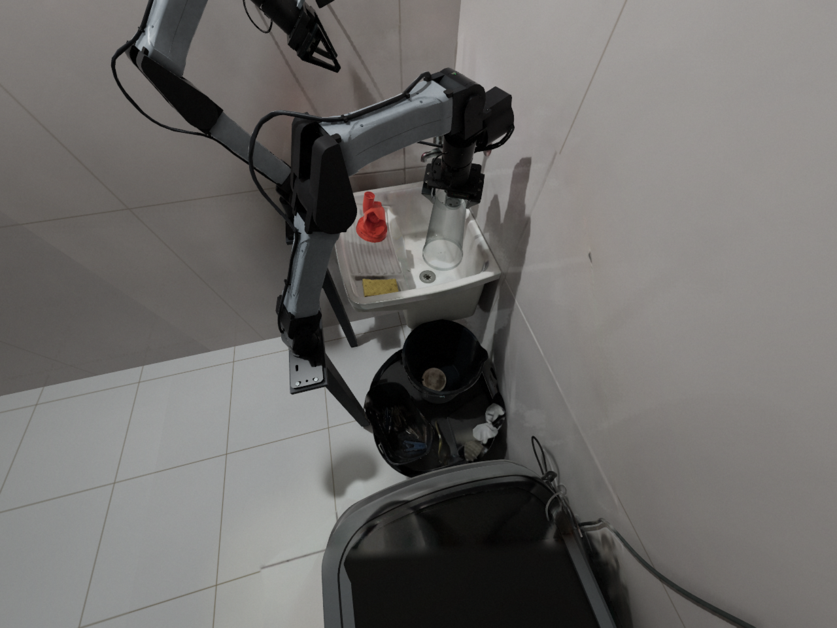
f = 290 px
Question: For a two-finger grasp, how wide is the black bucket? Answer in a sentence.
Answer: The width of the black bucket is about 26.4 cm.

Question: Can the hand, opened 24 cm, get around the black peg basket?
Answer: yes

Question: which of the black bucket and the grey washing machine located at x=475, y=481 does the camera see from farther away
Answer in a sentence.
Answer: Of the black bucket and the grey washing machine located at x=475, y=481, the one sitting further away is the black bucket.

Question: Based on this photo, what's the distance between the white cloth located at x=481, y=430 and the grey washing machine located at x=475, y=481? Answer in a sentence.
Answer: The segment joining the white cloth located at x=481, y=430 and the grey washing machine located at x=475, y=481 has a length of 36.6 cm.

